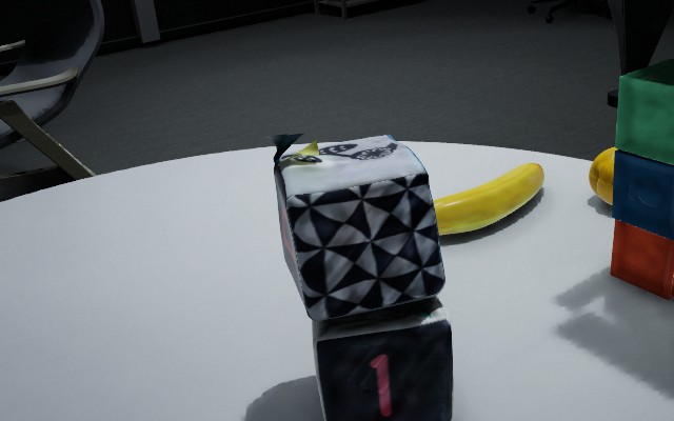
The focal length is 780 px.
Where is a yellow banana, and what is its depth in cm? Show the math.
Pixel: (498, 199)
Endpoints: (484, 184), (498, 219)
Apparent size = √((498 - 484)² + (219 - 184)²) = 38 px
True size ≈ 3.4 cm
Distance = focal length × true size / apparent size = 780 × 3.4 / 38 = 69.8 cm
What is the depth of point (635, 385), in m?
0.488
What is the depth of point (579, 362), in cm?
51.5
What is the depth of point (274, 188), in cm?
84.0
